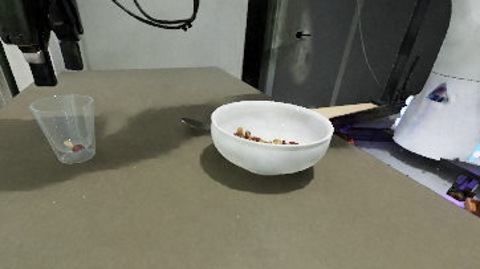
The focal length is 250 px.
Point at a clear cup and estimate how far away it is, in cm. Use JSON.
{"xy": [61, 121], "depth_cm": 31.6}
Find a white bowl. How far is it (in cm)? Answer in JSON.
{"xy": [310, 146], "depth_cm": 28.2}
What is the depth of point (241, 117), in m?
0.415
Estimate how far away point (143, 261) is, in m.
0.223
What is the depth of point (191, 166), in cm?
36.4
